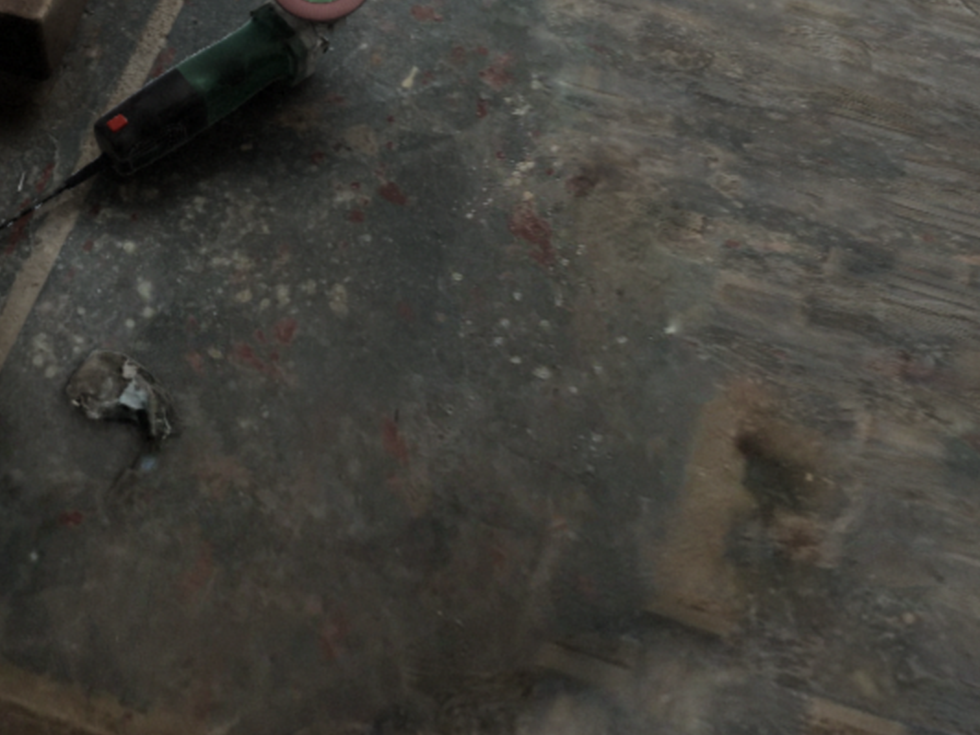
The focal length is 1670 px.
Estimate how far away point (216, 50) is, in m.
1.70
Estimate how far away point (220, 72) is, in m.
1.69
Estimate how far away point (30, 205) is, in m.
1.68
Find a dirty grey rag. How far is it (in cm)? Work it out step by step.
Pixel: (124, 393)
Endpoints: (79, 364), (172, 420)
Size in the image = √((172 - 79)² + (420 - 364)²) = 109 px
Real size ≈ 10.7 cm
Depth = focal length × real size / size in the image = 1670 × 10.7 / 109 = 163.9 cm
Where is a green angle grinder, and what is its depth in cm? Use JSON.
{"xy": [205, 96], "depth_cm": 168.7}
